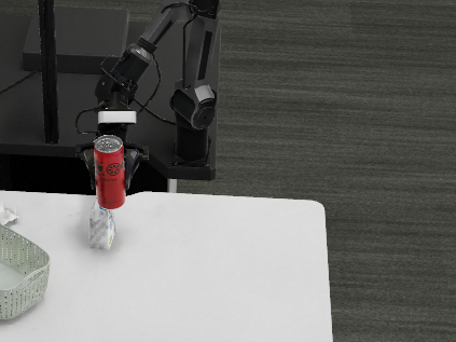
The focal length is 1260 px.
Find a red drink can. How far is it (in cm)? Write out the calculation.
Location: (106, 153)
Edges: (108, 134), (111, 210)
Span in pixels = sqrt((111 - 108)**2 + (210 - 134)**2) = 76 px
True span ~ 15.1 cm
Distance = focal length * true span / span in pixels = 1260 * 15.1 / 76 = 250.3 cm
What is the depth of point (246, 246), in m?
2.633
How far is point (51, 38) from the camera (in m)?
2.688
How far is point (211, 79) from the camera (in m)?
3.101
